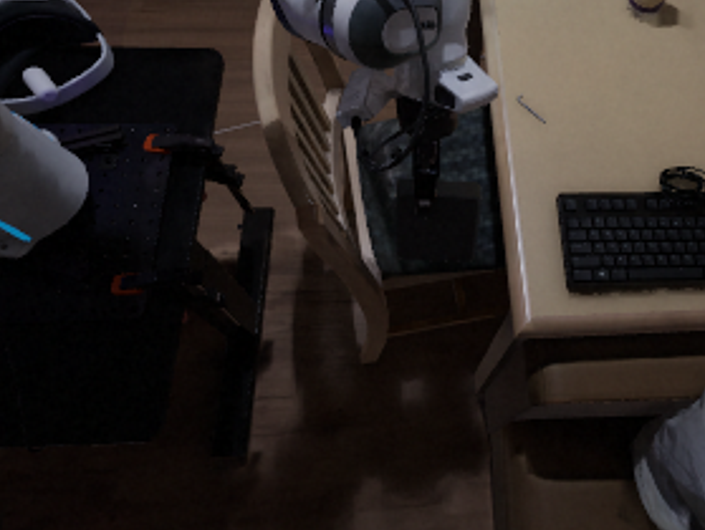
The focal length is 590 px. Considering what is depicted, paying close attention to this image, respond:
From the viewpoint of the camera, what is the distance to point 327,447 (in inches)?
58.92

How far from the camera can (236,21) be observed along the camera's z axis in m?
1.977

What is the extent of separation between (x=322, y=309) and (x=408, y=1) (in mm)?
1171

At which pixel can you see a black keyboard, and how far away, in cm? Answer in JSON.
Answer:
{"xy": [648, 235], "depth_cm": 76.2}

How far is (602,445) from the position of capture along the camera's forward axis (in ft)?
3.248

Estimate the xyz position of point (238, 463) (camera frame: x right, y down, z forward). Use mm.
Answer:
(-239, 448, 1510)

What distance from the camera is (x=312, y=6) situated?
0.586 metres

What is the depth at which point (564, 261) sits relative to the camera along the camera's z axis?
30.35 inches

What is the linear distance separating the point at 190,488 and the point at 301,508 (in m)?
0.259

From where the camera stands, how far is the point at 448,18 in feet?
1.960

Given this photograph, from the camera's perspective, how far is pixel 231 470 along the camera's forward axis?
150.7 cm

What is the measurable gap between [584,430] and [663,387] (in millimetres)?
244

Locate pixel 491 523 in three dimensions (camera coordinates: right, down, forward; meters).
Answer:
(0.338, 0.589, 1.396)

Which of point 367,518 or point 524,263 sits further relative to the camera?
point 367,518

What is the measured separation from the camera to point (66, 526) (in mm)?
1511

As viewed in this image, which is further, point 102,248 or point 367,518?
point 367,518

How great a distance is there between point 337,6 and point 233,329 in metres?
1.021

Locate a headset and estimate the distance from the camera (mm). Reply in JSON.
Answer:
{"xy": [8, 46], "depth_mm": 1001}
